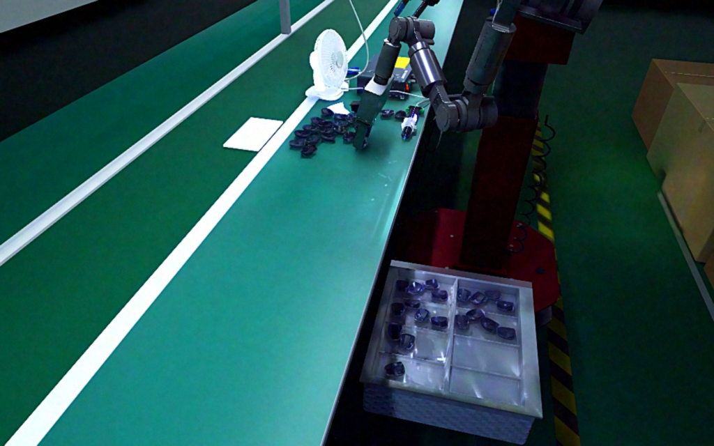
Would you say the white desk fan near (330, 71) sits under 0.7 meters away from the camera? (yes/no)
no
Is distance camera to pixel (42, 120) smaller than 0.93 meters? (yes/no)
no
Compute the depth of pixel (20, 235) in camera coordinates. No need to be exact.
around 1.0 meters
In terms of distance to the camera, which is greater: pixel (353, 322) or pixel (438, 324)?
pixel (438, 324)
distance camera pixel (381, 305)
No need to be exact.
around 1.2 meters
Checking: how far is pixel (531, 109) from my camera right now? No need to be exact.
around 1.3 meters
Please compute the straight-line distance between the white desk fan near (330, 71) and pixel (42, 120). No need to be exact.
around 0.9 meters
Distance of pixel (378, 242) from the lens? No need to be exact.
around 1.0 meters
